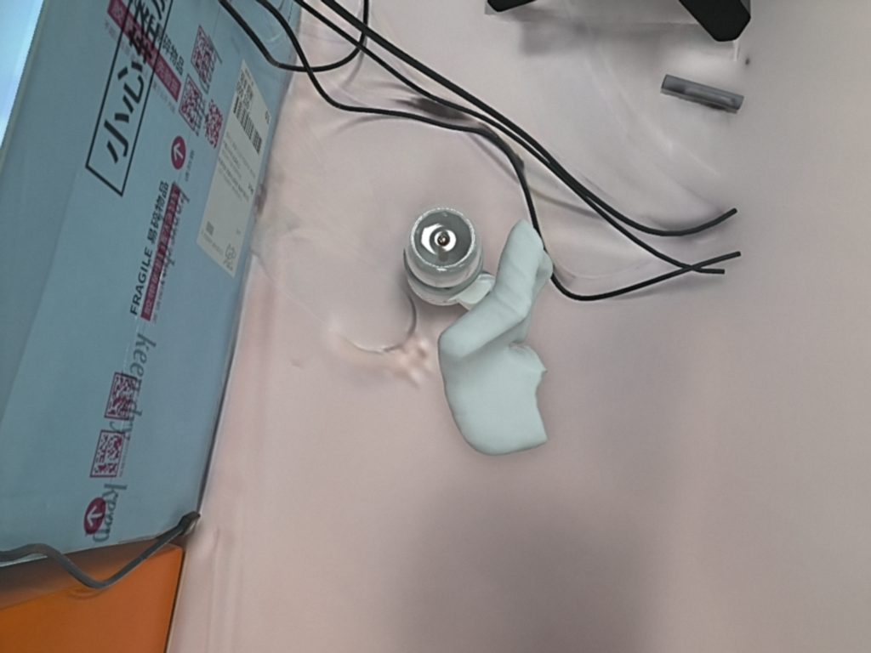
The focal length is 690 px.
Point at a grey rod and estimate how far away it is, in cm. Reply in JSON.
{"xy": [678, 83], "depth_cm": 52.4}
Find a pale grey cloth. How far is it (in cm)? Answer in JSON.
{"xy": [489, 377], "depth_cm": 46.4}
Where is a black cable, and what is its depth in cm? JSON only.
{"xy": [526, 190], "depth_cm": 51.6}
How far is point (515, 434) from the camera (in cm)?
45.9
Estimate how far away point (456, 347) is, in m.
0.430
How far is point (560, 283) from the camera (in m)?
0.501
